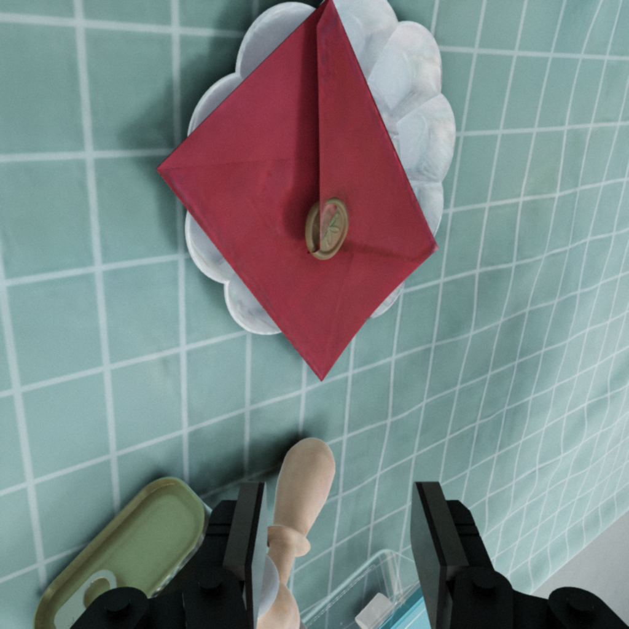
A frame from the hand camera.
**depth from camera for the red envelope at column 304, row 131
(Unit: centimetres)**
29.7

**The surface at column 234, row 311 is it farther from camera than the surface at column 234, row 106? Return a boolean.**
true

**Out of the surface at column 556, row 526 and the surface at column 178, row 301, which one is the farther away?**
surface at column 556, row 526

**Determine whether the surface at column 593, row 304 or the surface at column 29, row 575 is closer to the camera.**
surface at column 29, row 575

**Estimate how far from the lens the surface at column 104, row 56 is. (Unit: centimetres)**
24.6

